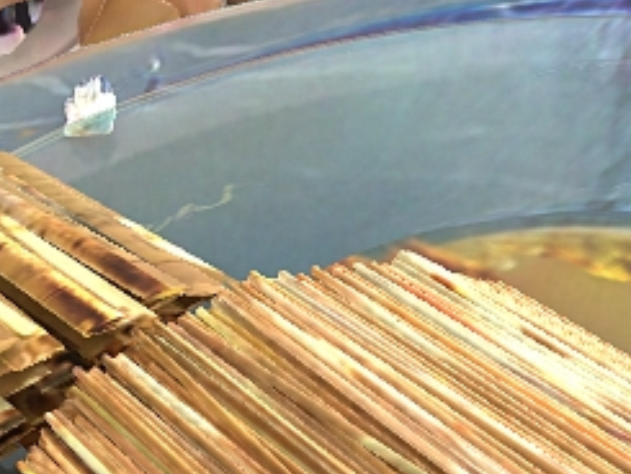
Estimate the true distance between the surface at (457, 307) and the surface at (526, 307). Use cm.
6.4
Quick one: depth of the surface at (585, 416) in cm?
87.0
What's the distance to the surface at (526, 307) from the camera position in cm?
102.1
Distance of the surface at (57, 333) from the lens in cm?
102.0
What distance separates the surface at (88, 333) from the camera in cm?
97.9
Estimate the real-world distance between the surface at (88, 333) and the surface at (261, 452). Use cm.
17.6
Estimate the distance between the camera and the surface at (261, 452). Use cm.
84.3
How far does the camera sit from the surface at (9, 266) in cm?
104.8
